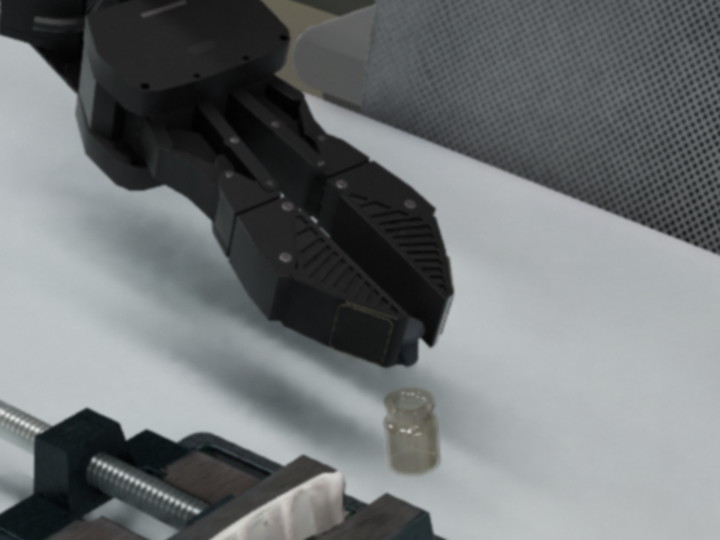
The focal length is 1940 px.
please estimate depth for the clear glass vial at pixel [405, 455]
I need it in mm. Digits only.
747
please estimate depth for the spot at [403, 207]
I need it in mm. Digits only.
755
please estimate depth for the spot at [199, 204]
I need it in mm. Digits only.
763
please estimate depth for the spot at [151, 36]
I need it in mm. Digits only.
777
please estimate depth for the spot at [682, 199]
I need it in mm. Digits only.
957
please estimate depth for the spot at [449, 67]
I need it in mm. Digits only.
1056
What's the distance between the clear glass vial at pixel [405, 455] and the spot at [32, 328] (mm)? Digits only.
220
